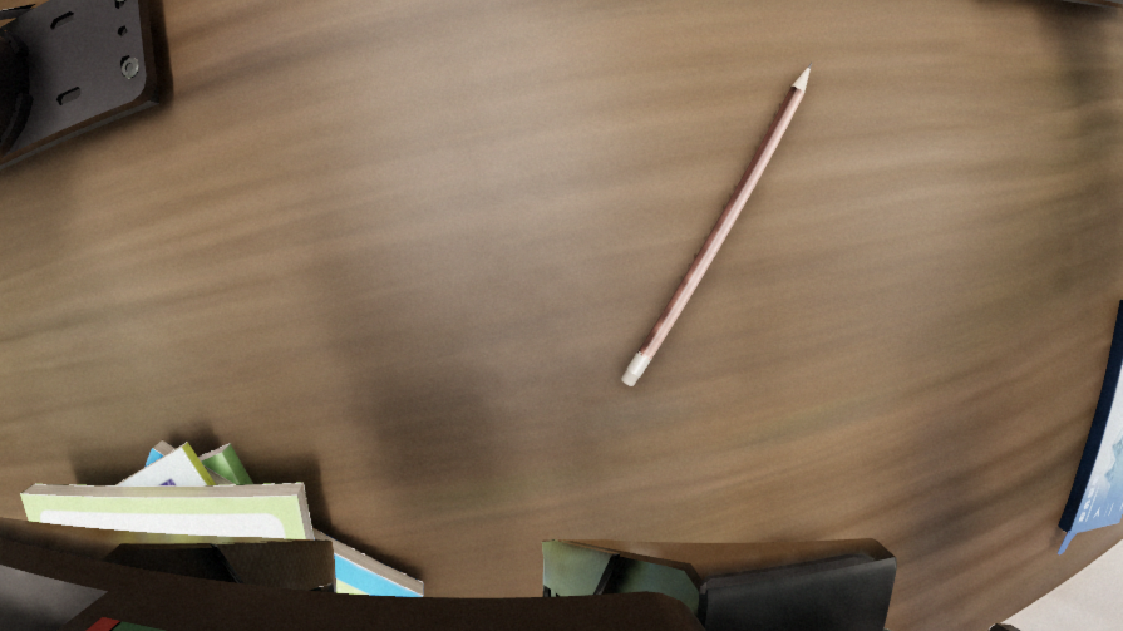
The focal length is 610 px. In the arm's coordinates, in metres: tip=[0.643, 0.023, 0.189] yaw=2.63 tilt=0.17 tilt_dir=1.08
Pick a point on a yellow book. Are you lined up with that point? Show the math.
Yellow book: at (172, 467)
Spot straight below the gripper: (462, 368)
Offset right in the image: about -0.134 m
Offset up in the image: about -0.040 m
Image right, in the arm's axes = (cos(yaw), sin(yaw)) = (cos(2.63), sin(2.63)) = (-0.872, 0.490)
Image up, in the arm's axes = (-sin(yaw), cos(yaw)) = (-0.490, -0.872)
Move = offset right * image right + offset up * image up = -0.134 * (-0.872, 0.490) + (-0.040) * (-0.490, -0.872) = (0.136, -0.031) m
Goal = tip + move = (0.643, 0.023) + (0.136, -0.031) = (0.779, -0.008) m
Length of the move = sqrt(0.136^2 + (-0.031)^2) = 0.139 m
Lined up (within 0.02 m)? 0.139 >= 0.02, so no
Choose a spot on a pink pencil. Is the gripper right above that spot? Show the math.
Pink pencil: at (757, 168)
Spot straight below the gripper: (462, 368)
Offset right in the image: about 0.136 m
Offset up in the image: about 0.095 m
Image right, in the arm's axes = (cos(yaw), sin(yaw)) = (cos(2.63), sin(2.63)) = (-0.872, 0.490)
Image up, in the arm's axes = (-sin(yaw), cos(yaw)) = (-0.490, -0.872)
Move = offset right * image right + offset up * image up = 0.136 * (-0.872, 0.490) + 0.095 * (-0.490, -0.872) = (-0.165, -0.016) m
Goal = tip + move = (0.643, 0.023) + (-0.165, -0.016) = (0.478, 0.007) m
Length of the move = sqrt((-0.165)^2 + (-0.016)^2) = 0.166 m
Lined up (within 0.02 m)? 0.166 >= 0.02, so no
